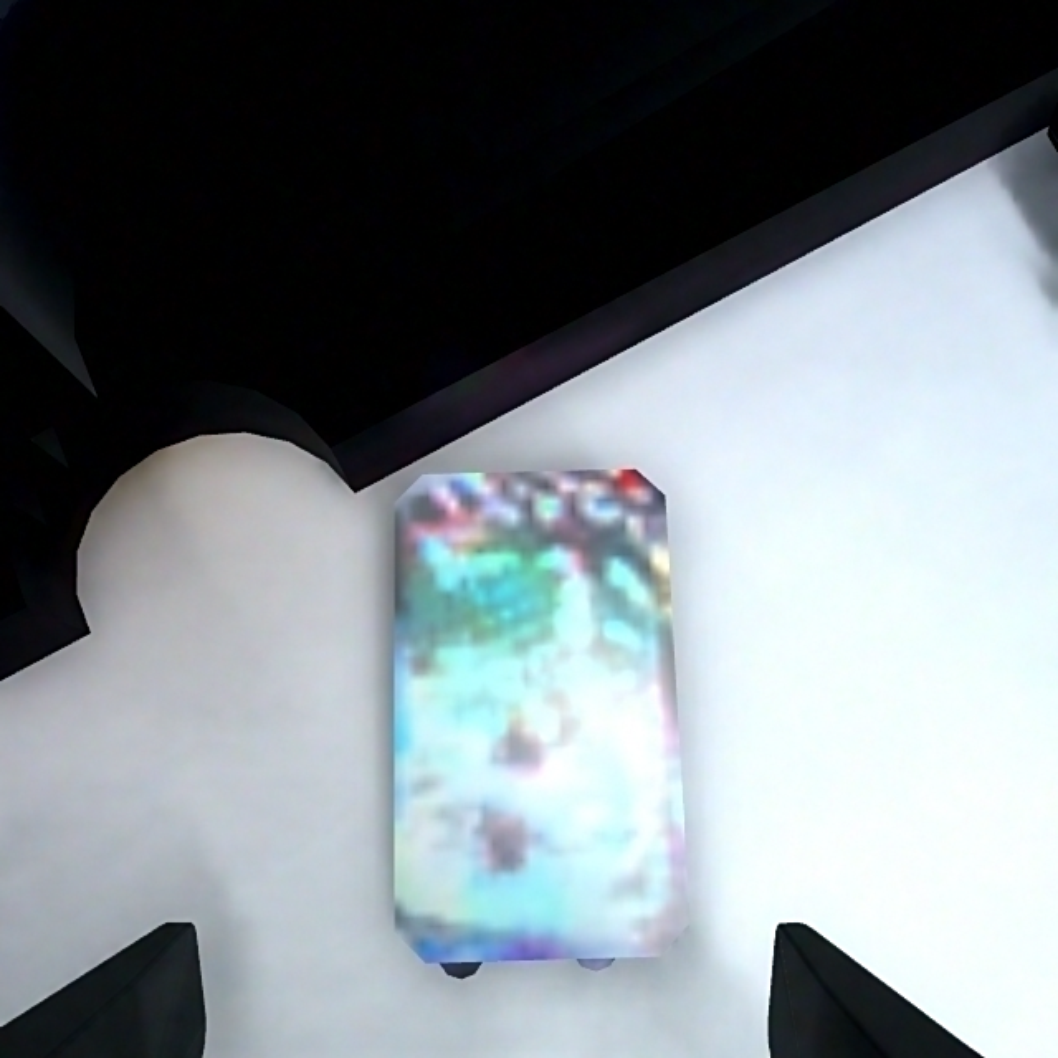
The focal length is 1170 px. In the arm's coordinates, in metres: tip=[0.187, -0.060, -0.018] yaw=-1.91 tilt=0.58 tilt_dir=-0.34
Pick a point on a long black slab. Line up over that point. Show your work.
Long black slab: pixel (759, 187)
Where the gripper would land: (496, 937)
Error right in the image ≈ 0.038 m
Error up in the image ≈ 0.103 m
Image right, in the arm's axes = (cos(yaw), sin(yaw)) = (cos(-1.91), sin(-1.91)) = (-0.333, -0.943)
Image up, in the arm's axes = (-sin(yaw), cos(yaw)) = (0.943, -0.333)
Move = error right × image right + error up × image up = 0.038 × (-0.333, -0.943) + 0.103 × (0.943, -0.333) = (0.084, -0.070) m
Goal = tip + move = (0.187, -0.060) + (0.084, -0.070) = (0.271, -0.130) m
Distance to move = √(0.084² + (-0.070)²) = 0.109 m
Lined up to begin with (within 0.02 m)? 0.109 ≥ 0.02, so no
